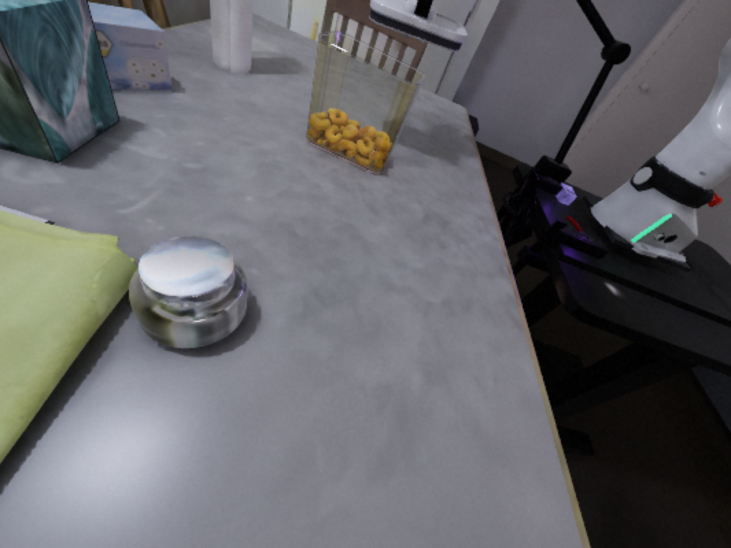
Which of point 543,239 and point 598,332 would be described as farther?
point 598,332

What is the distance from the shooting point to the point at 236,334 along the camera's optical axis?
269 millimetres

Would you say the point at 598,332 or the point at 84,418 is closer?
the point at 84,418

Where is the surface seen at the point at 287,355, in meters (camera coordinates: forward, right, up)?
(0.270, -0.067, -0.072)

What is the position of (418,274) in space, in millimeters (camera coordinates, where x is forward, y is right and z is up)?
(391, 73, -1)

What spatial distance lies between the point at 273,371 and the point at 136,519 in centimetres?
11.2

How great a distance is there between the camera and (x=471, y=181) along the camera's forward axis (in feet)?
2.086

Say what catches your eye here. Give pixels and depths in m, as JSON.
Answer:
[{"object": "silver round jar lid", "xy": [166, 276], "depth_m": 0.220}, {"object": "white lid", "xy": [432, 28], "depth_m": 0.454}, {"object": "white paper towel roll", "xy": [226, 54], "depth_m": 0.593}, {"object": "clear storage container", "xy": [366, 89], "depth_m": 0.436}]

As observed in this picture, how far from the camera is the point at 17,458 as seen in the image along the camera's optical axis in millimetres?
185

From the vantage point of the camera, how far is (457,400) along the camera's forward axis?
0.948ft

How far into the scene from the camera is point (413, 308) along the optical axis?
35.0 centimetres

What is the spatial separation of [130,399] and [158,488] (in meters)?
0.063

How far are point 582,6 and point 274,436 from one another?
1114 millimetres

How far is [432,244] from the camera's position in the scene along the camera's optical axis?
44.4 centimetres

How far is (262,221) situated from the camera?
14.56 inches

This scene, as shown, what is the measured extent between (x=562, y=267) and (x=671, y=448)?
1.491m

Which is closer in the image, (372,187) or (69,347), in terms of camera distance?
(69,347)

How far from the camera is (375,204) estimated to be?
1.529ft
